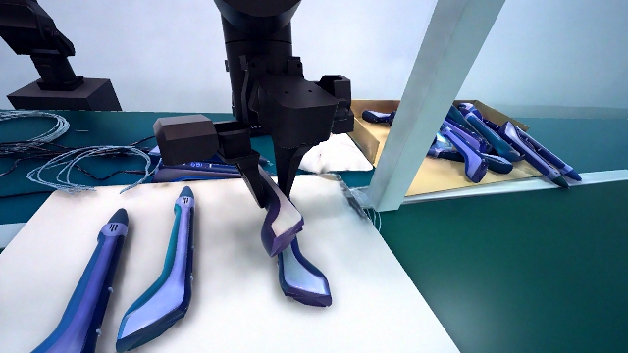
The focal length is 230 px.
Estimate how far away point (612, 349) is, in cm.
25.3
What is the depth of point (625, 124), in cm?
97.5
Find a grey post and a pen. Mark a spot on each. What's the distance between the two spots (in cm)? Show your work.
Grey post: at (454, 37), depth ~ 21.8 cm
Pen: at (287, 226), depth ~ 20.4 cm
Offset across the image ~ 23.5 cm
Depth offset = 21.8 - 20.4 = 1.4 cm
Straight-line distance = sqrt(offset across the image**2 + depth offset**2) = sqrt(23.5**2 + 1.4**2) = 23.5 cm
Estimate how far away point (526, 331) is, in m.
0.255
